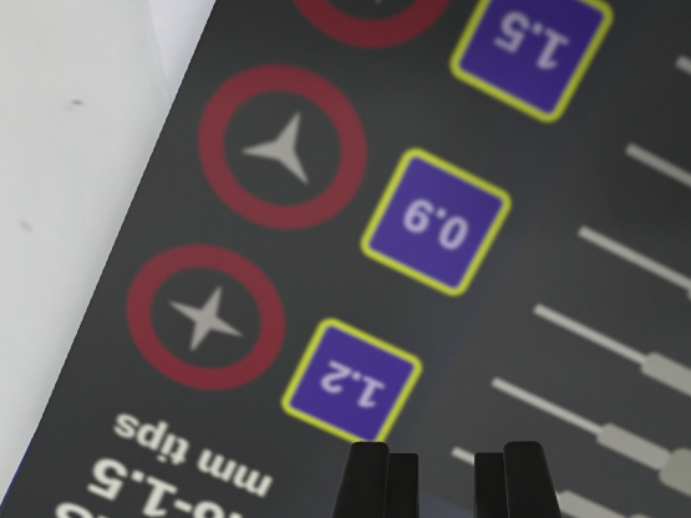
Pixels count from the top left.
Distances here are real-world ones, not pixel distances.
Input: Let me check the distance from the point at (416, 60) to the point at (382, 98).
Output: 0.7 cm
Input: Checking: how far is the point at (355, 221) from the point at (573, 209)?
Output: 3.2 cm
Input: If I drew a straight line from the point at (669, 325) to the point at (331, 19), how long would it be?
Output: 6.7 cm
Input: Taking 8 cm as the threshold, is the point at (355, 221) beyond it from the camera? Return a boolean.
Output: True
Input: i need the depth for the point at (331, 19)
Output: 18.2 cm
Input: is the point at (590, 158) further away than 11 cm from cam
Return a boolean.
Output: True
